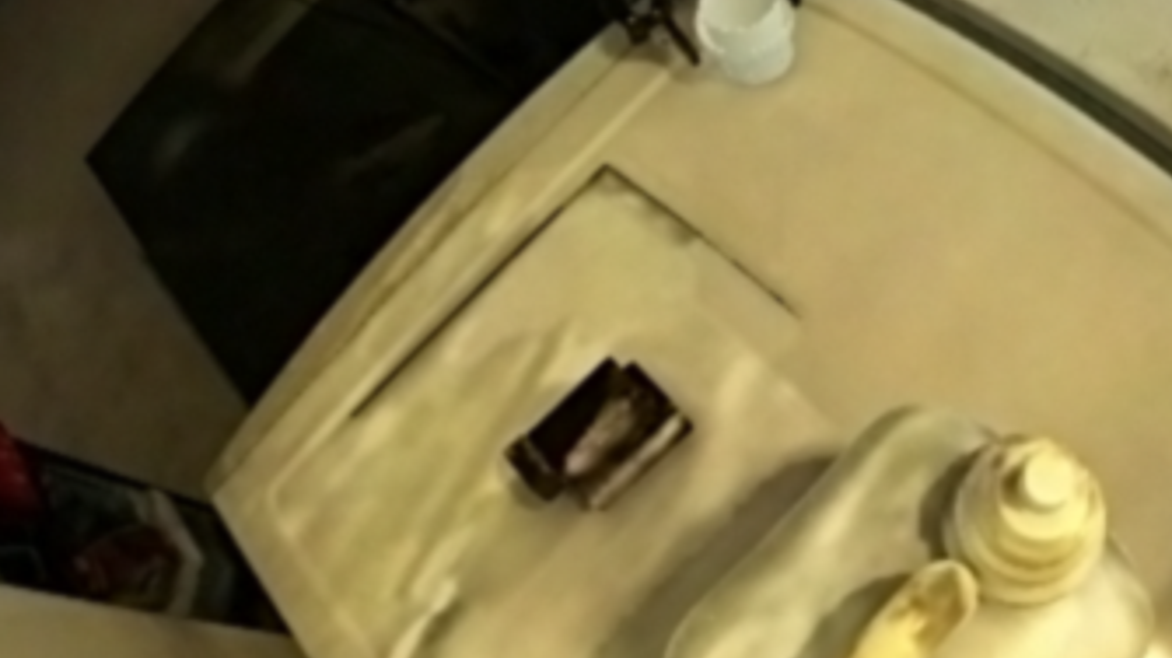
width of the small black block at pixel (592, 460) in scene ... 73 millimeters
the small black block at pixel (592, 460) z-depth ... 562 millimeters
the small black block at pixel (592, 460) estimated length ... 104 millimeters
